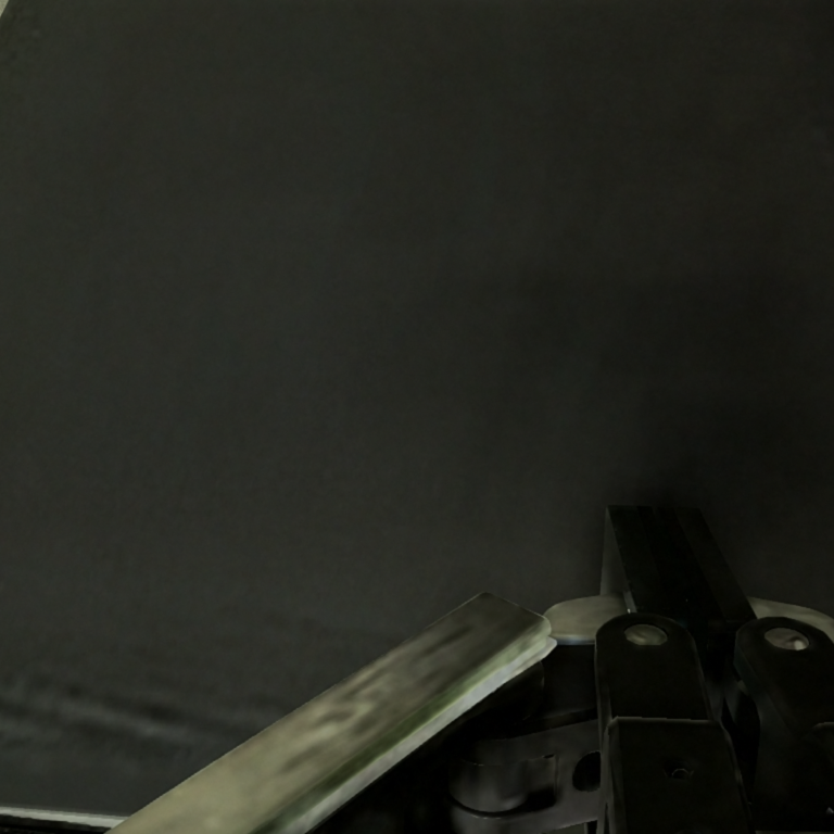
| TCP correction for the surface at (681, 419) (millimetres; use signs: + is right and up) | [10, 15] |
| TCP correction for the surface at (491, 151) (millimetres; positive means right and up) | [-24, 57] |
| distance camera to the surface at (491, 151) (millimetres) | 240 |
